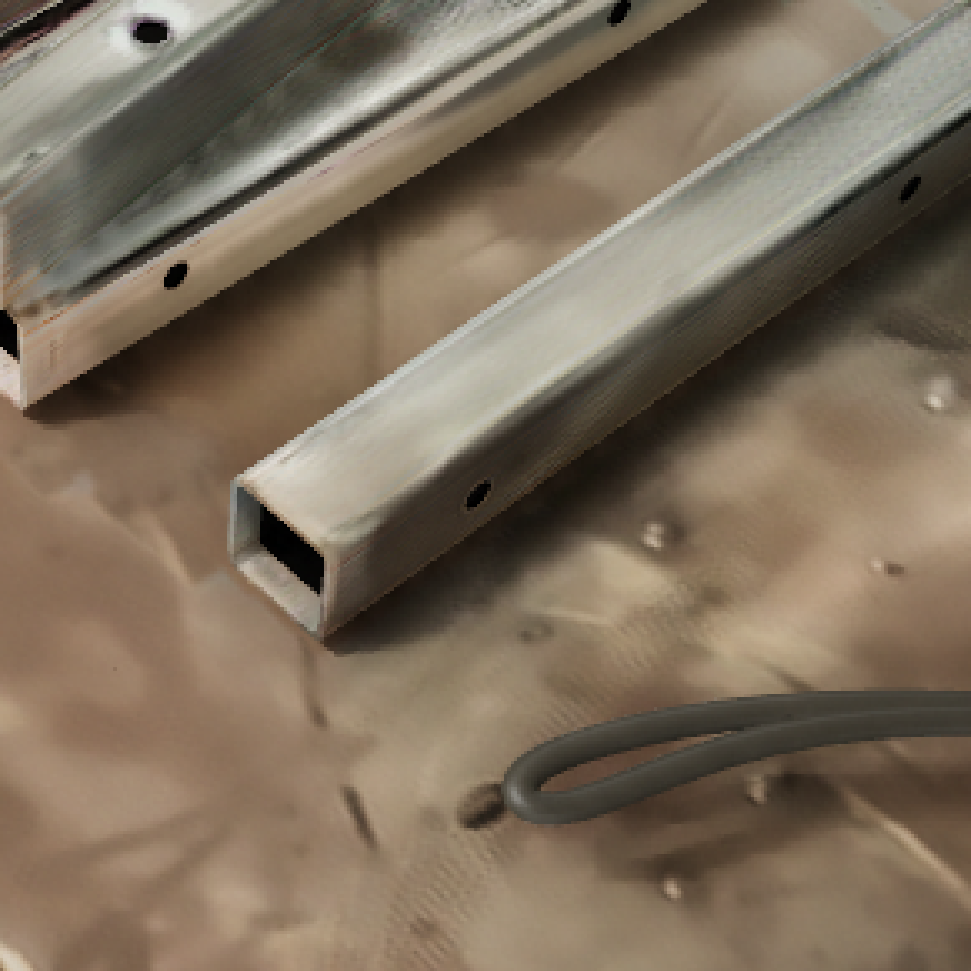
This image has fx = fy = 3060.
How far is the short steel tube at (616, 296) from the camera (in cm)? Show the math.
Real span ≈ 2.0 cm
Edge pixels: (582, 247), (679, 383)
Apparent span = sqrt((679 - 582)^2 + (383 - 247)^2) = 167 px
Distance from the camera = focal length * real span / apparent span = 3060 * 2.0 / 167 = 36.6 cm
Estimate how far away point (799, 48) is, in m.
0.395
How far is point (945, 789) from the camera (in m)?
0.324
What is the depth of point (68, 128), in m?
0.333
